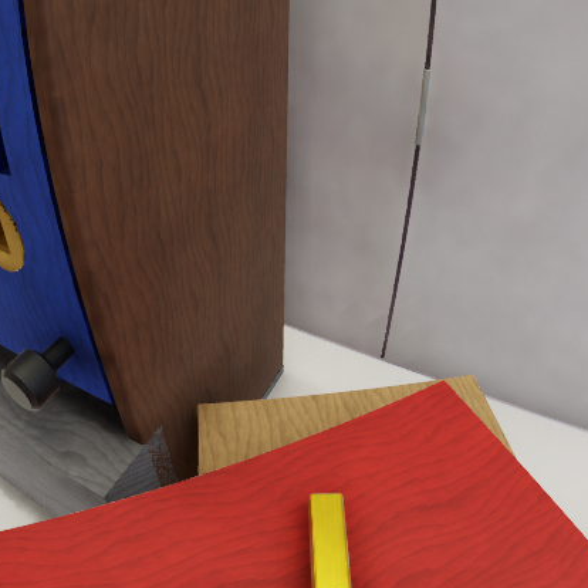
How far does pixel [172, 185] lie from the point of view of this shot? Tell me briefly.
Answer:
169 millimetres from the camera.
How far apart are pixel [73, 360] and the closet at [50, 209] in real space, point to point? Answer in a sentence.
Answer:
The distance is about 72 millimetres.
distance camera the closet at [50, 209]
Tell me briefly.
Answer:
Close to 133 millimetres.
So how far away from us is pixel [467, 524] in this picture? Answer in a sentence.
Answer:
The camera is 149 millimetres from pixel [467, 524].
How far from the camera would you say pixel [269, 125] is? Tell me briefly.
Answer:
Depth: 229 millimetres.
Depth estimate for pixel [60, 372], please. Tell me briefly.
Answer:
193 millimetres from the camera.
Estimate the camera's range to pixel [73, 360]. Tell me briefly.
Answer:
Around 180 millimetres.
